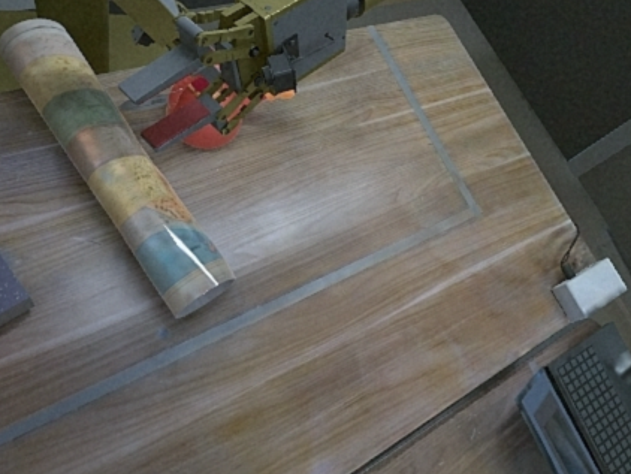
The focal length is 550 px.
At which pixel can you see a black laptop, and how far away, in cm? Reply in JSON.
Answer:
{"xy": [588, 426], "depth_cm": 101.1}

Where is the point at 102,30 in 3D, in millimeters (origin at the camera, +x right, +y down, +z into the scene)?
(-485, -473, 1263)

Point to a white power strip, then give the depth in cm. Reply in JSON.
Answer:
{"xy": [588, 299], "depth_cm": 101.2}

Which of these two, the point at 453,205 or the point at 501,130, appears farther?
the point at 501,130

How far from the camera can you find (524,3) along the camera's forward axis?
2.30 m

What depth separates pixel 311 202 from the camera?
0.96 metres

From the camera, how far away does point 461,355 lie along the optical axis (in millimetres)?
944

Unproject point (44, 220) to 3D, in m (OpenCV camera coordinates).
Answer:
(-0.385, -0.026, 0.819)

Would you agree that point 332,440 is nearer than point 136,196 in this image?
No

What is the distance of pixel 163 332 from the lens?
32.08 inches

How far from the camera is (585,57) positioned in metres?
2.15

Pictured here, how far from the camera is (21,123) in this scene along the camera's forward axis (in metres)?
0.86

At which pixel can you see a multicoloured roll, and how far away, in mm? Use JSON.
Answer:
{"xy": [87, 108], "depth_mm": 791}

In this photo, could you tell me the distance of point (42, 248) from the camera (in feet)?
2.64

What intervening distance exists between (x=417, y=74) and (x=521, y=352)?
1.973 feet

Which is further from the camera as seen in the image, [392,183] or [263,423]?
[392,183]

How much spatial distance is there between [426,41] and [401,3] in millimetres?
1446

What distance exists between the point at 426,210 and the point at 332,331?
30.4cm

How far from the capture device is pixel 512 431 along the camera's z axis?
38.68 inches

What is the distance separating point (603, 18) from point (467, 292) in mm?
1646
